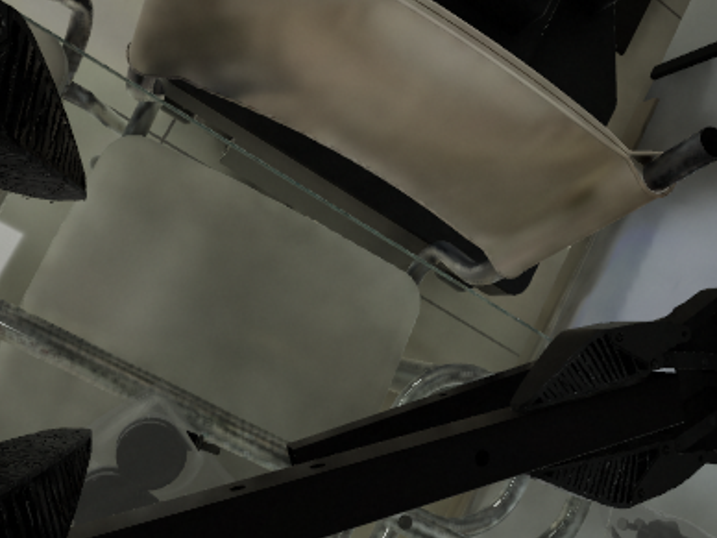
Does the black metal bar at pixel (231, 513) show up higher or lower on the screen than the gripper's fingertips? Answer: lower
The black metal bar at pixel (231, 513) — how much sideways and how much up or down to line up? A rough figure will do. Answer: 1 inch right, then 3 inches down
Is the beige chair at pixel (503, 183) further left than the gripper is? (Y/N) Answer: N
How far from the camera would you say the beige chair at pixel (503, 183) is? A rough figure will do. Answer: about 23 inches
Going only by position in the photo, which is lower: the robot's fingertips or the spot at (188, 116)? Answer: the robot's fingertips
